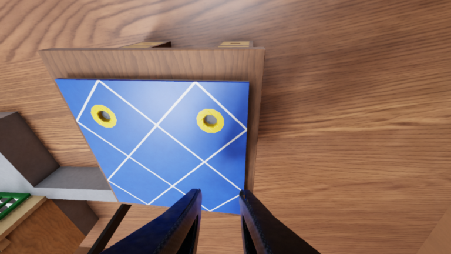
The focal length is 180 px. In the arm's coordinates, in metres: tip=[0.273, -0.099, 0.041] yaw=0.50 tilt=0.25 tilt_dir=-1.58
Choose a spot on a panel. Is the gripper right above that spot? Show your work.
Panel: at (164, 148)
Going straight down, the gripper lands at: (226, 163)
Gap right in the image ≈ -0.047 m
Gap up in the image ≈ 0.010 m
Image right, in the arm's axes = (cos(yaw), sin(yaw)) = (cos(0.50), sin(0.50)) = (0.878, 0.479)
Image up, in the arm's axes = (-sin(yaw), cos(yaw)) = (-0.479, 0.878)
Move = gap right × image right + gap up × image up = -0.047 × (0.878, 0.479) + 0.010 × (-0.479, 0.878) = (-0.046, -0.014) m
Goal = tip + move = (0.273, -0.099) + (-0.046, -0.014) = (0.227, -0.113) m
Length of the move = √((-0.046)² + (-0.014)²) = 0.048 m
Lined up (within 0.02 m)? 0.048 ≥ 0.02, so no
